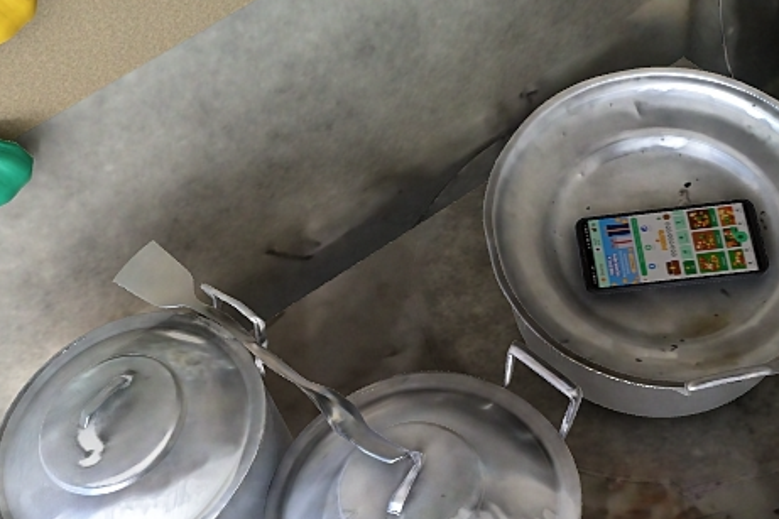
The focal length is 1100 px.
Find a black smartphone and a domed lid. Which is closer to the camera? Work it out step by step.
Black smartphone: at (700, 229), depth ~ 104.0 cm
Domed lid: at (112, 486), depth ~ 93.4 cm
Depths: 93.4 < 104.0
Closer to the camera: domed lid
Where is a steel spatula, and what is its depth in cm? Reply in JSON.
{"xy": [169, 291], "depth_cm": 109.0}
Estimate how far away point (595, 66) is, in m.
1.477
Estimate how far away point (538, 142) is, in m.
1.087
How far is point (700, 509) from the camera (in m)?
1.024
